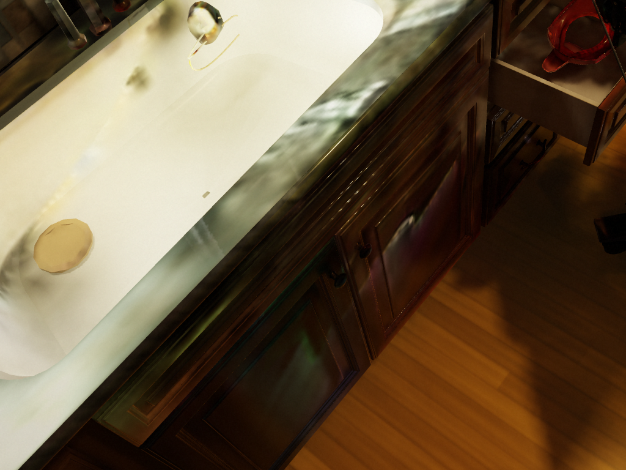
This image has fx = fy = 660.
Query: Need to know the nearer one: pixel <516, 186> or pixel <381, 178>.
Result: pixel <381, 178>
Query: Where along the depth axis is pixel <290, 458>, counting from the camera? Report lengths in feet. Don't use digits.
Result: five feet
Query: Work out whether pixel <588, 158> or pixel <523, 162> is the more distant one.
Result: pixel <523, 162>
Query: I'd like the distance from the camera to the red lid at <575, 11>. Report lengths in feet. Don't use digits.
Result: four feet
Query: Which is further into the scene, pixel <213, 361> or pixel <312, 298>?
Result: pixel <312, 298>
